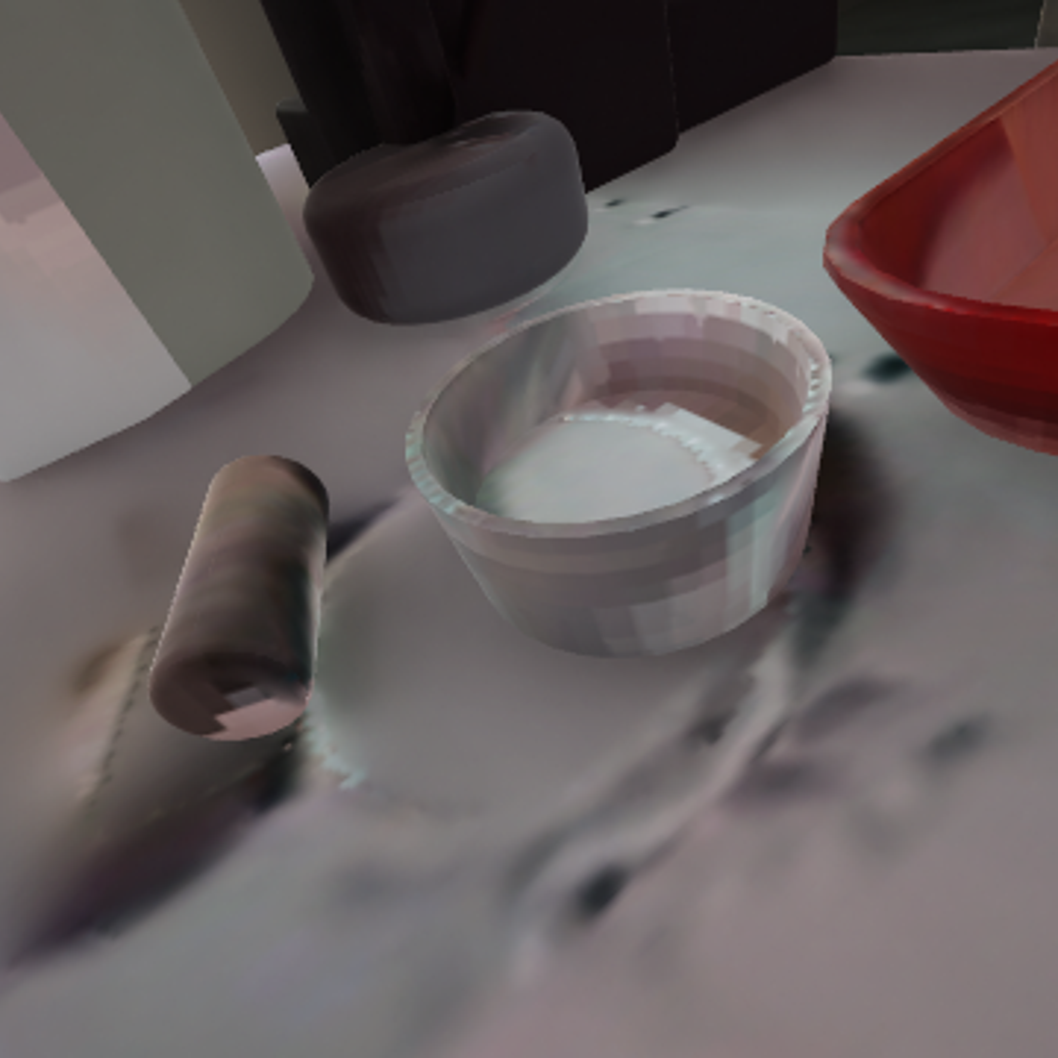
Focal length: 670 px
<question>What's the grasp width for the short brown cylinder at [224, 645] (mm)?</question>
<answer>approx. 18 mm</answer>
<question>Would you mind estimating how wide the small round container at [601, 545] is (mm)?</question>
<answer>approx. 44 mm</answer>
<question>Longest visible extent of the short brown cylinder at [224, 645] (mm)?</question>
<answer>approx. 39 mm</answer>
